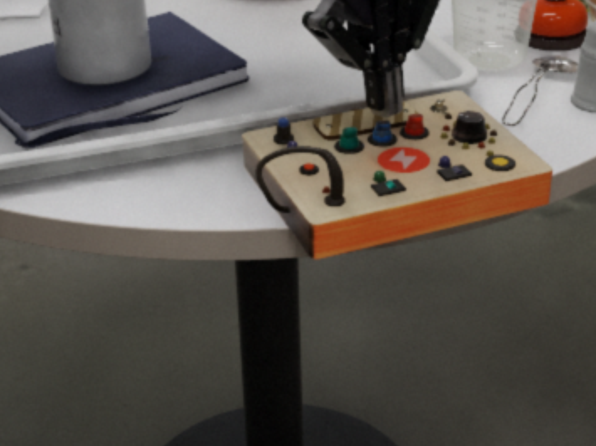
* **point-to-point distance the grey shaker @ (591, 72)–the notebook @ (170, 77):** 359 mm
* **distance from camera to the notebook @ (170, 77):** 1039 mm
* **distance pixel (93, 383) to pixel (96, 326):** 149 mm
* **far object the grey shaker @ (591, 72) vs pixel (54, 314):** pixel (54, 314)
* **further back: pixel (235, 101) or pixel (303, 321):** pixel (303, 321)
* **proximity winner pixel (93, 383) vs pixel (452, 180):** pixel (452, 180)
